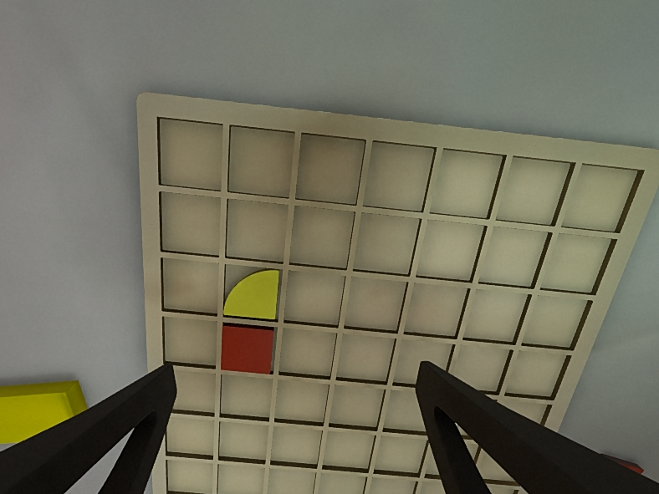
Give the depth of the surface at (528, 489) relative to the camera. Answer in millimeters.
Roughly 61 millimeters.

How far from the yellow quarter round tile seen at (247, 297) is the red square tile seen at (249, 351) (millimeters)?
Roughly 29 millimeters.

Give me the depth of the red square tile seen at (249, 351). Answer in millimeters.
Roughly 140 millimeters.

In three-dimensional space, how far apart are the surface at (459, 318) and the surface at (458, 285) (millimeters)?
Roughly 19 millimeters.

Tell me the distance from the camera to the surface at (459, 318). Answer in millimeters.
Roughly 150 millimeters.

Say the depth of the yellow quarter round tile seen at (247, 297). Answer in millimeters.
Roughly 133 millimeters.

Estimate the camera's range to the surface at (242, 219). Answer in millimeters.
Roughly 128 millimeters.

